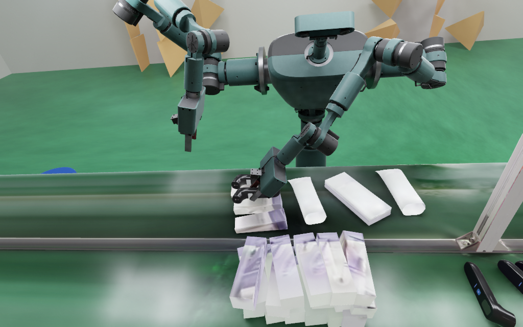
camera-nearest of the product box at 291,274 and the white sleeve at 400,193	The product box
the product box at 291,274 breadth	5.0 cm
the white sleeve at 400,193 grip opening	6.9 cm
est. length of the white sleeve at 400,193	18.1 cm
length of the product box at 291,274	16.3 cm
